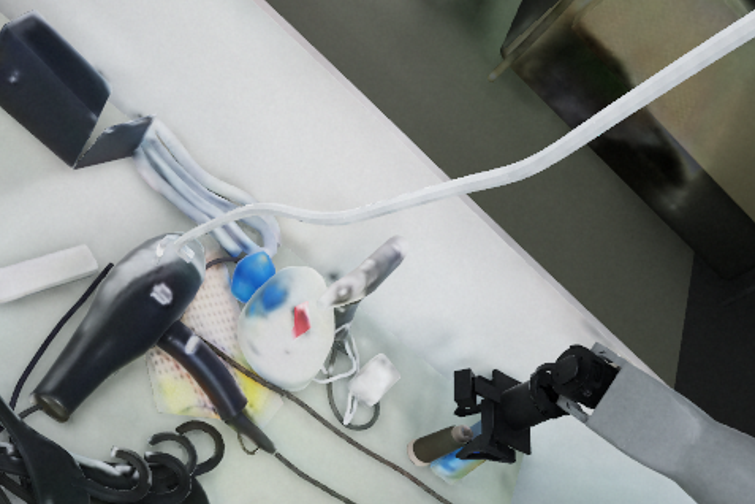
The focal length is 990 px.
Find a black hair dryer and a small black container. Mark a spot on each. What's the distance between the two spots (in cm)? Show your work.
Black hair dryer: at (124, 305), depth ≈ 112.0 cm
Small black container: at (73, 92), depth ≈ 118.1 cm
Difference across the image ≈ 26.8 cm
Depth difference = 118.1 − 112.0 = 6.1 cm
Total distance = √(difference across the image² + depth difference²) = √(26.8² + 6.1²) = 27.5 cm
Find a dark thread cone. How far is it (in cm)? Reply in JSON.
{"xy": [445, 439], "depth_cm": 135.5}
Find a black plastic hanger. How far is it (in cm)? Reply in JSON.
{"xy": [56, 488], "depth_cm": 101.5}
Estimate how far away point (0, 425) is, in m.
1.04
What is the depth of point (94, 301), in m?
1.13
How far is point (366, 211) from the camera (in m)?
0.53
